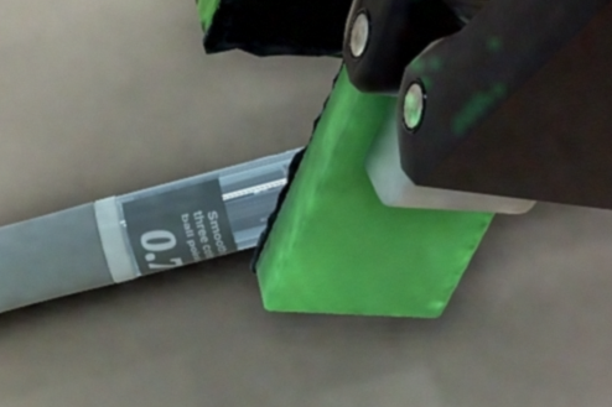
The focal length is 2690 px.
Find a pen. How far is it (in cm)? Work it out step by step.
Pixel: (191, 224)
Endpoints: (7, 225), (28, 304)
Size in pixels = sqrt((28 - 7)^2 + (304 - 225)^2) = 82 px
Real size ≈ 1.0 cm
Depth = focal length * real size / size in pixels = 2690 * 1.0 / 82 = 32.8 cm
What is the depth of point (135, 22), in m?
0.37
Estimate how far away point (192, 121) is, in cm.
35.7
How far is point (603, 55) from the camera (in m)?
0.24
